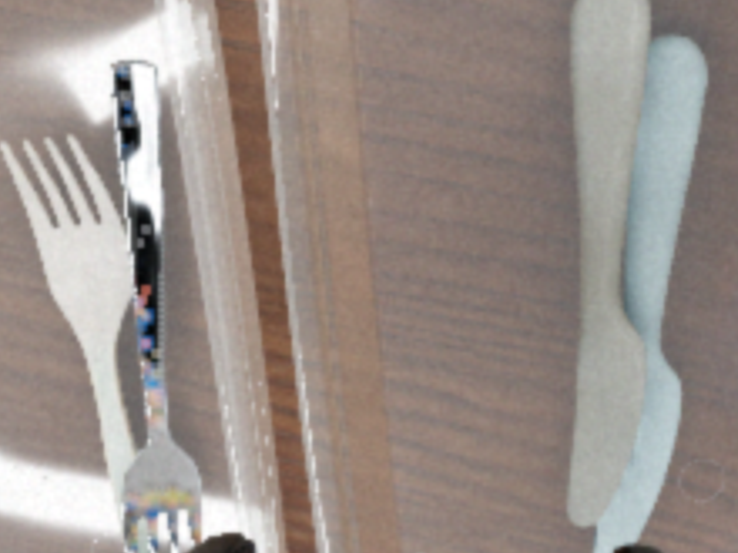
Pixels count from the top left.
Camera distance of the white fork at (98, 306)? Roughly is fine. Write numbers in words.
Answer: Ten inches.
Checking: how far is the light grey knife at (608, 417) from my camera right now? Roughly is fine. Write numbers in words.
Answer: Ten inches.
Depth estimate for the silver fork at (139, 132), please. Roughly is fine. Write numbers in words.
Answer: Ten inches.
